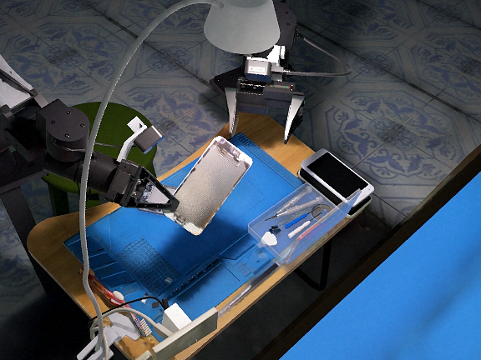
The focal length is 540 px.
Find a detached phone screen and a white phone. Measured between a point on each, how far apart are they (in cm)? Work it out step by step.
Detached phone screen: at (196, 210), depth ≈ 84.6 cm
White phone: at (346, 181), depth ≈ 111.3 cm
Difference across the image ≈ 27.8 cm
Depth difference = 111.3 − 84.6 = 26.7 cm
Total distance = √(difference across the image² + depth difference²) = √(27.8² + 26.7²) = 38.5 cm
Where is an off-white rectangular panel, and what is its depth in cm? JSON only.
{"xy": [199, 324], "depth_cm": 80.6}
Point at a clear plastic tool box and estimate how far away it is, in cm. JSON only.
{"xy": [294, 247], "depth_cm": 94.6}
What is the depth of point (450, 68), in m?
2.20
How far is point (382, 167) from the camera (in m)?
1.80
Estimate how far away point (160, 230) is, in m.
1.04
